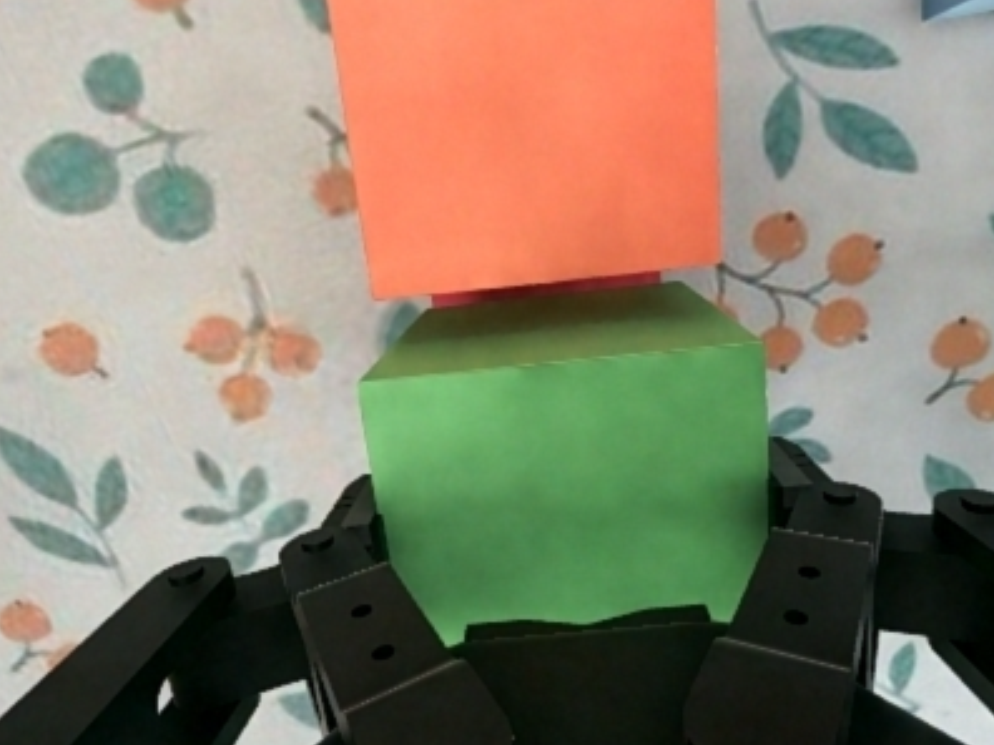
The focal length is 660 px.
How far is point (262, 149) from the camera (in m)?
0.259
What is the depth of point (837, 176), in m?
0.262
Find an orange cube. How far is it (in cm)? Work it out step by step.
Position in the image: (535, 139)
Edge pixels: (341, 99), (717, 57)
Apparent size = sqrt((717 - 341)^2 + (99 - 57)^2) = 378 px
True size ≈ 6.9 cm
Depth = focal length * true size / apparent size = 660 * 6.9 / 378 = 12.0 cm
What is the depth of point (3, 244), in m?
0.266
